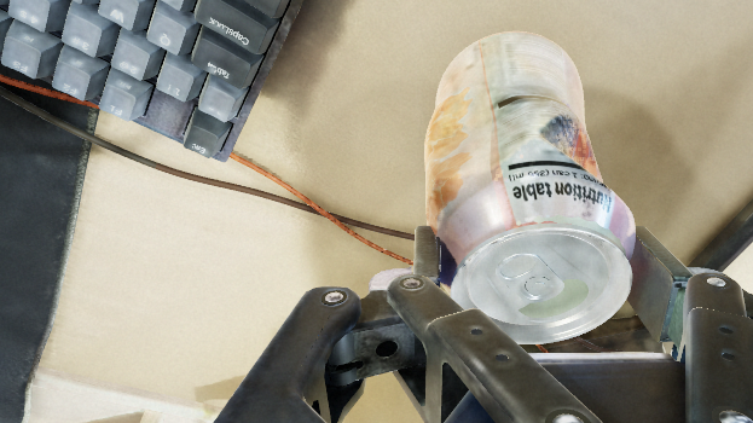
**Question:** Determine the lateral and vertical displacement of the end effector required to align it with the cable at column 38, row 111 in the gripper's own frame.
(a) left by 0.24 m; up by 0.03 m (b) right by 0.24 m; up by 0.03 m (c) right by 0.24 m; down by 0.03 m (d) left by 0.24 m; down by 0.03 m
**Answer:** a

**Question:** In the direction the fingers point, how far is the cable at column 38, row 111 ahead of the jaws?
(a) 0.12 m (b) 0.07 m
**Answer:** a

